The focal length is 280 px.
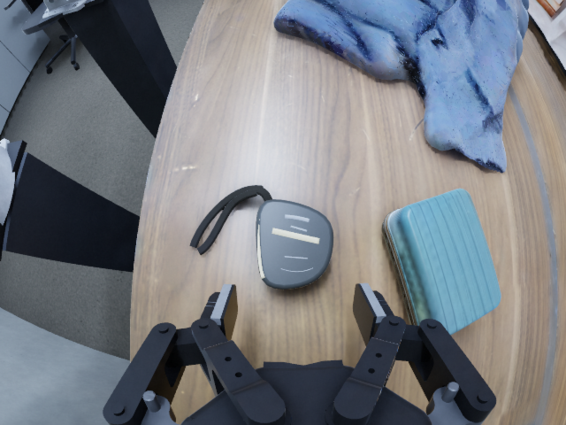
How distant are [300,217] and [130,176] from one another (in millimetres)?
1240

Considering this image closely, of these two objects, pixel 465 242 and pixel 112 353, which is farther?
pixel 112 353

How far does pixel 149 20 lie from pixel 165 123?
529 millimetres

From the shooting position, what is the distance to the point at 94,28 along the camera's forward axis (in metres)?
0.425

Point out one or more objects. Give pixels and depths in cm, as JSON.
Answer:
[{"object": "teal ribbed case", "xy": [422, 234], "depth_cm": 18.4}, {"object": "dark grey rounded case", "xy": [308, 242], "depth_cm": 20.3}]

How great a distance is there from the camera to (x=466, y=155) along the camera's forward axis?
246 mm

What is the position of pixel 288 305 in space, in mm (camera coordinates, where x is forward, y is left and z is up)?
(220, -5, -77)

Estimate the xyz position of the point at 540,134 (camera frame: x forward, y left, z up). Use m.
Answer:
(0.270, -0.382, 0.116)

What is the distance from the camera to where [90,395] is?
0.564 m

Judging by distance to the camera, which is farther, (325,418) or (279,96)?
(279,96)

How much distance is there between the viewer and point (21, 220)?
0.262 m

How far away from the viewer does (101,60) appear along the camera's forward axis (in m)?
0.529

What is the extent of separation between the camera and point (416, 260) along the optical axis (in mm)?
183

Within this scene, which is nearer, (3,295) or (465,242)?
(465,242)

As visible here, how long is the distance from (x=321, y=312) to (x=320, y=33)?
0.970 feet

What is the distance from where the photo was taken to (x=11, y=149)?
0.255 metres

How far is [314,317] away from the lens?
21.8 cm

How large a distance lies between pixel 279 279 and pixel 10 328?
1533mm
